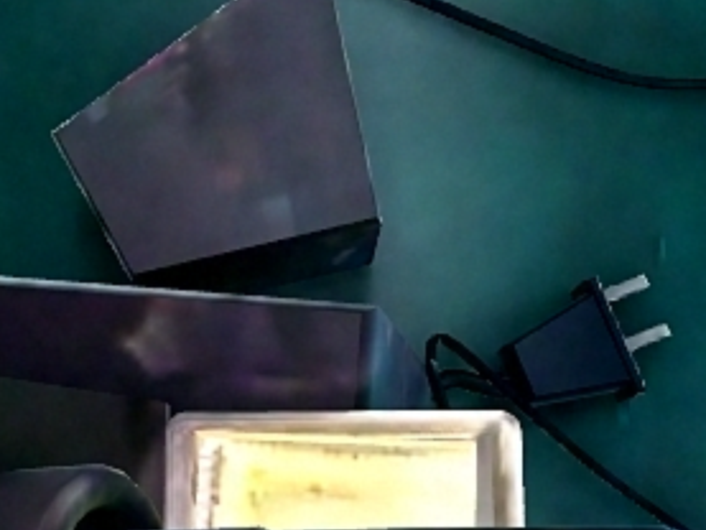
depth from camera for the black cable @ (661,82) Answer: ~34.4 cm.
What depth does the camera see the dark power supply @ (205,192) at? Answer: ~28.1 cm.
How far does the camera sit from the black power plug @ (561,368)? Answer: ~30.3 cm.
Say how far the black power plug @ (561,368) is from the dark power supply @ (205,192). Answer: ~11.6 cm.
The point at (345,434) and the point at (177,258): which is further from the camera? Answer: The point at (177,258).
